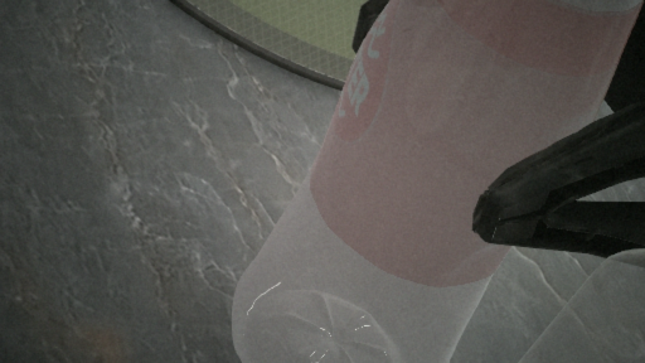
Distance from the point at 281,119 to the point at 629,159?
Options: 0.041 m | 0.088 m | 0.192 m
0.192 m
Which is nearer to the camera, would you say: the point at 629,159 or the point at 462,349?
Options: the point at 462,349 | the point at 629,159
the point at 629,159
is the point at 600,251 further away than 0.24 m from cam
Options: No | Yes
Yes
Using depth, how far is the point at 63,40 from the point at 462,349?
Options: 0.026 m | 0.047 m | 0.084 m | 0.152 m
0.152 m
Depth of the point at 252,121 from the viewer?
Options: 0.261 m | 0.526 m | 0.371 m
0.526 m
camera to the point at 63,40 distance pls
Options: 0.352 m | 0.507 m | 0.731 m | 0.244 m
0.507 m
